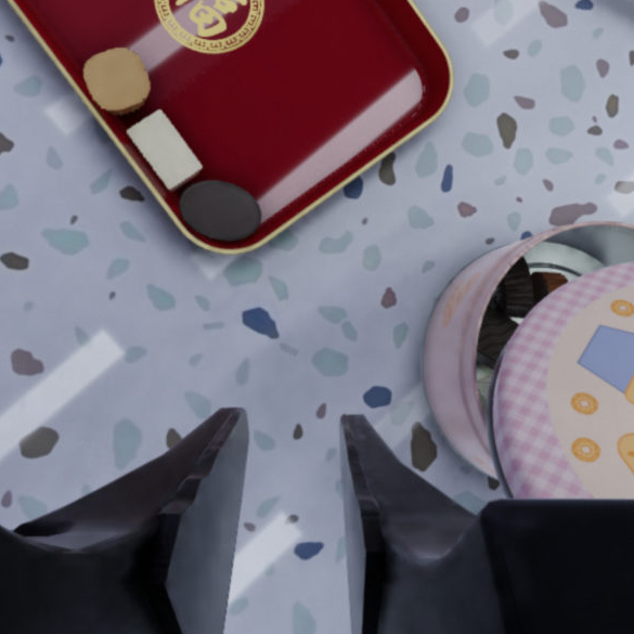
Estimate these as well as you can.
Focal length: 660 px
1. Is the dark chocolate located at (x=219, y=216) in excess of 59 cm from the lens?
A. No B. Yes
A. No
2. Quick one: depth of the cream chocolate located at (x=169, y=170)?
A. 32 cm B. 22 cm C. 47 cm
A. 32 cm
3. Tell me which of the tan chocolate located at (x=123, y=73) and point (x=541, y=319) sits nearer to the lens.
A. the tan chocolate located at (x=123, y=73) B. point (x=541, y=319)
B. point (x=541, y=319)
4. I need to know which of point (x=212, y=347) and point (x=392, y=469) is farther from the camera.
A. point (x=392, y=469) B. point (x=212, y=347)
B. point (x=212, y=347)
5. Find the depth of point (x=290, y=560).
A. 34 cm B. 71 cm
A. 34 cm
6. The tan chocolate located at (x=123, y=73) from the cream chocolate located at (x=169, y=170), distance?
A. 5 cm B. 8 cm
A. 5 cm
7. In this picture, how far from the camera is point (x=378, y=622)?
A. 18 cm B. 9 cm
B. 9 cm
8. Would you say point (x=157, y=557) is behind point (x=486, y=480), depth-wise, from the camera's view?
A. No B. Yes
A. No
